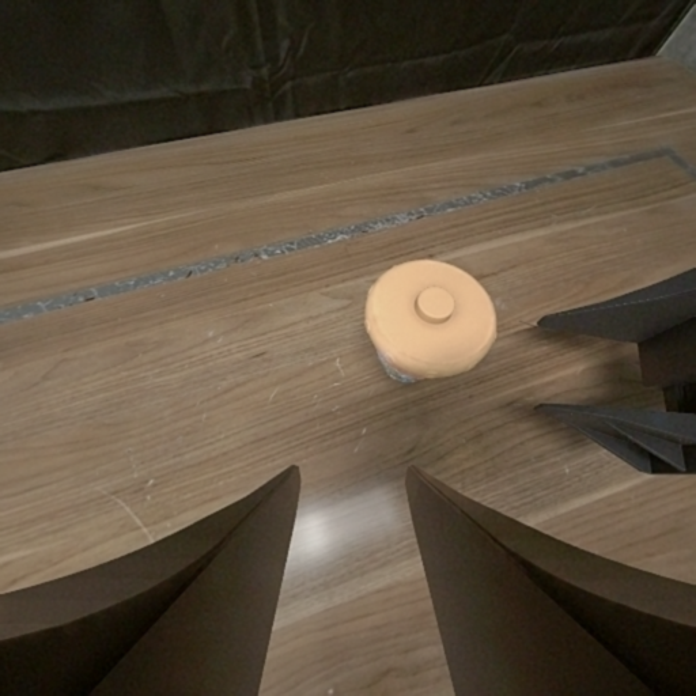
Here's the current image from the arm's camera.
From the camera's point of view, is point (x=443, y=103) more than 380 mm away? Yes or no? yes
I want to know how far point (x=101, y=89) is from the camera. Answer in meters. 0.363 m
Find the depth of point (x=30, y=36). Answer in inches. 12.1 in
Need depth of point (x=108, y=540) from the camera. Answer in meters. 0.227 m
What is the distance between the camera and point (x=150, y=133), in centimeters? 42.0 cm
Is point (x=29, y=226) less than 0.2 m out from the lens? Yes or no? no
